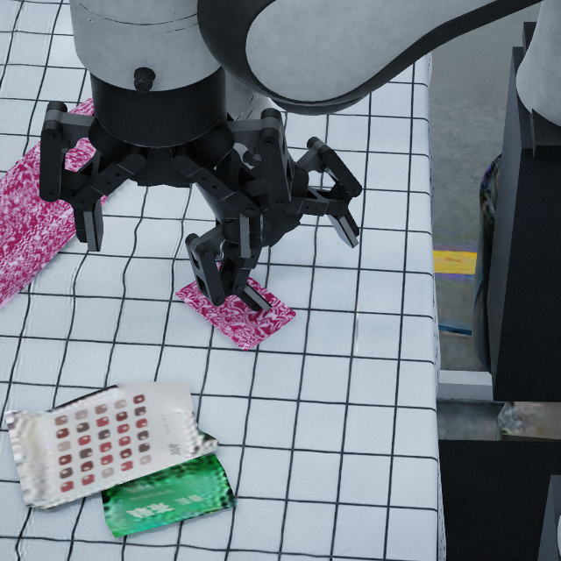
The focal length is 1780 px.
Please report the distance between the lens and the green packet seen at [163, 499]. about 1.33 m
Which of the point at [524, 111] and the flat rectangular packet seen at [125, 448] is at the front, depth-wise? the flat rectangular packet seen at [125, 448]
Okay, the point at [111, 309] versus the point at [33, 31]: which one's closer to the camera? the point at [111, 309]
